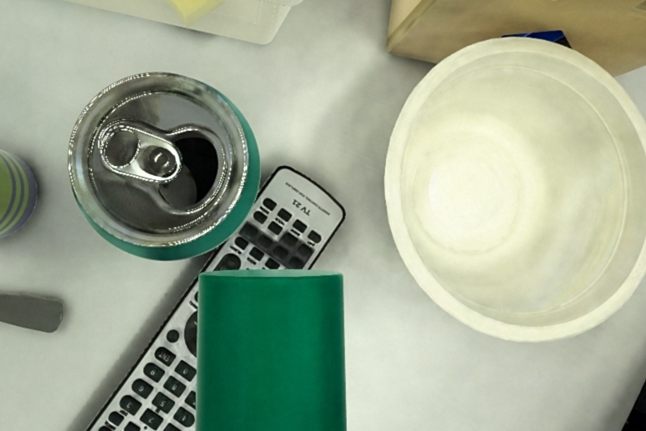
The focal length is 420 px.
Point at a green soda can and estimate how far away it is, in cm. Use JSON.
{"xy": [192, 142], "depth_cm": 23.9}
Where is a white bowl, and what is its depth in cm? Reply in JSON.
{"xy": [503, 240], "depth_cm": 26.5}
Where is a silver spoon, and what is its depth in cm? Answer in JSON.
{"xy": [45, 317], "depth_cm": 22.9}
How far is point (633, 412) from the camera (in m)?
0.365
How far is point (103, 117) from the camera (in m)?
0.131
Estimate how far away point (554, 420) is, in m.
0.268
